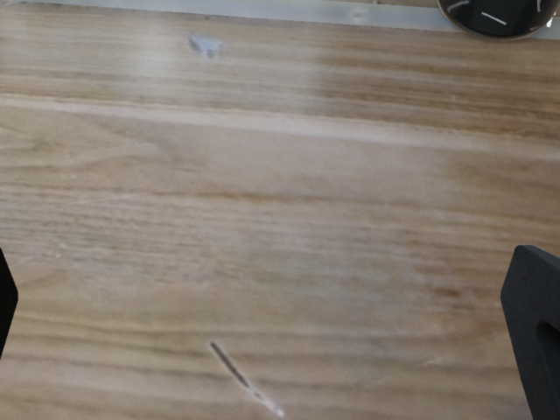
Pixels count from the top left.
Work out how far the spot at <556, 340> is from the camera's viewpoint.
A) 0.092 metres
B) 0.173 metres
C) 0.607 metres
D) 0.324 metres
A
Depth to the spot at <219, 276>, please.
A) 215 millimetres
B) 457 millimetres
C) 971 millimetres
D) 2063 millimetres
A
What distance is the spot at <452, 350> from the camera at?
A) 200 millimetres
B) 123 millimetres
A
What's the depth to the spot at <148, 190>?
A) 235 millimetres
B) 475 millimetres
A
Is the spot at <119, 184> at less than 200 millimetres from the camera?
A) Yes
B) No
B
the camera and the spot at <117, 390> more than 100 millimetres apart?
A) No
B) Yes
B
